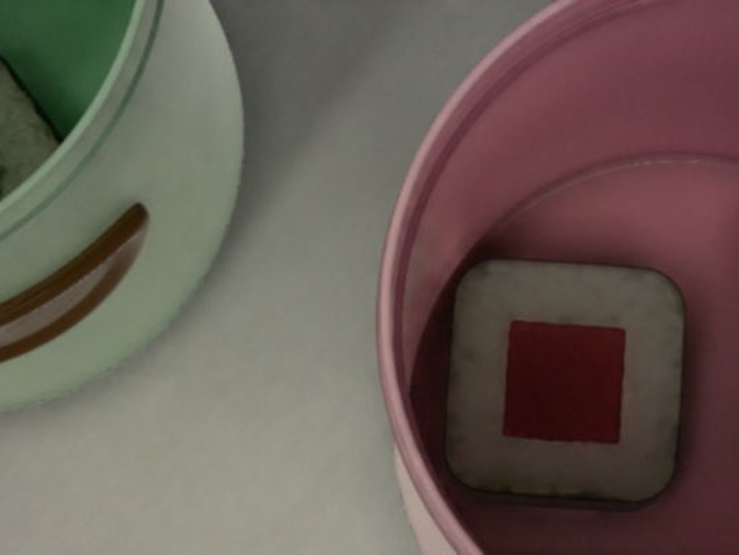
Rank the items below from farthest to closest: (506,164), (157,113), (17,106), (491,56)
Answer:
1. (17,106)
2. (506,164)
3. (157,113)
4. (491,56)

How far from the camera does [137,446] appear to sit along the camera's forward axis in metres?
0.580

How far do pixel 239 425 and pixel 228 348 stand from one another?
0.015 meters

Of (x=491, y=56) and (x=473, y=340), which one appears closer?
(x=491, y=56)

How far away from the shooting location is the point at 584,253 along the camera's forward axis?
1.883ft

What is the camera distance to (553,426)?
54.3cm

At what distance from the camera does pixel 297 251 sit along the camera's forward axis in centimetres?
58.5

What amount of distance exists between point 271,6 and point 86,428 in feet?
0.291

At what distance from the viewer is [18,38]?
1.913ft

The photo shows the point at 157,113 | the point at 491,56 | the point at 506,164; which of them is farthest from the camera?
the point at 506,164

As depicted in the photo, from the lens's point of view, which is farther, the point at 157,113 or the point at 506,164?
the point at 506,164

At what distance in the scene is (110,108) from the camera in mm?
436

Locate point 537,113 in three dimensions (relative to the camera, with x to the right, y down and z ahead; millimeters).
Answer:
(27, -26, 490)

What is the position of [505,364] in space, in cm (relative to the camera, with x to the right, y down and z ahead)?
(2.4, 1.5, 54.5)

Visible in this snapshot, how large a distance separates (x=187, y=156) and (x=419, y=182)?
0.296 feet

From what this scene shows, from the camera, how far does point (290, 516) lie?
0.577m

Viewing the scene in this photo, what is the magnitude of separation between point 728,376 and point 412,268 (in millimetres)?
125

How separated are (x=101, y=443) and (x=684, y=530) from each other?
111 millimetres

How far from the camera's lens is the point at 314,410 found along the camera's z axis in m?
0.580

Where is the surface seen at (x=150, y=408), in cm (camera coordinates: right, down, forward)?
(-4.2, 2.5, 58.1)

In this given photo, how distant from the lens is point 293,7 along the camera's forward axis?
1.943 feet

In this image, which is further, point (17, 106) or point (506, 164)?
point (17, 106)
